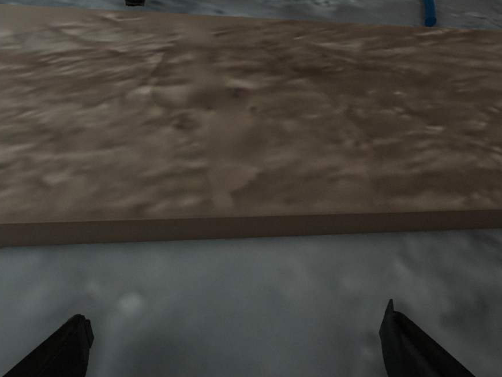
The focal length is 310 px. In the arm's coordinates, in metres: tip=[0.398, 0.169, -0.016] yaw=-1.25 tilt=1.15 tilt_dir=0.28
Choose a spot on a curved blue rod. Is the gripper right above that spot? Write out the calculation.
Curved blue rod: at (428, 6)
Where the gripper would land: (233, 340)
Gap right in the image: about 0.185 m
Gap up in the image: about 0.285 m
Image right, in the arm's axes = (cos(yaw), sin(yaw)) = (cos(-1.25), sin(-1.25)) = (0.315, -0.949)
Image up, in the arm's axes = (-sin(yaw), cos(yaw)) = (0.949, 0.315)
Move = gap right * image right + gap up * image up = 0.185 * (0.315, -0.949) + 0.285 * (0.949, 0.315) = (0.329, -0.086) m
New position = tip + move = (0.398, 0.169) + (0.329, -0.086) = (0.727, 0.083) m
Distance to move = sqrt(0.329^2 + (-0.086)^2) = 0.340 m
Lined up (within 0.02 m)? 0.340 >= 0.02, so no
